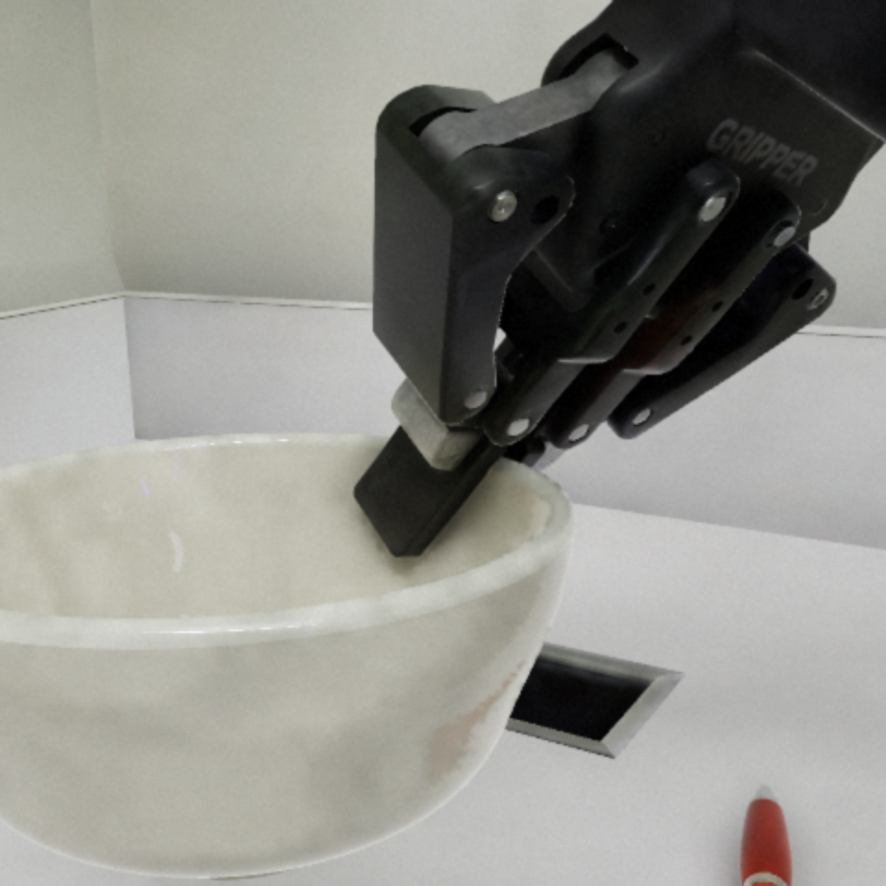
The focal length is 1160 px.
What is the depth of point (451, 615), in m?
0.169
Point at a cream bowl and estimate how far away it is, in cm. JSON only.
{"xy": [364, 687], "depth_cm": 16.6}
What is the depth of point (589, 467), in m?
0.628
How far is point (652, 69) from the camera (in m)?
0.183
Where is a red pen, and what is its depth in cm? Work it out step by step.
Position in the image: (765, 813)
Endpoints: (742, 834), (787, 834)
Size in pixels = 787 - 742 = 45 px
True size: about 1.2 cm
Depth = focal length * true size / size in pixels = 1160 * 1.2 / 45 = 30.9 cm
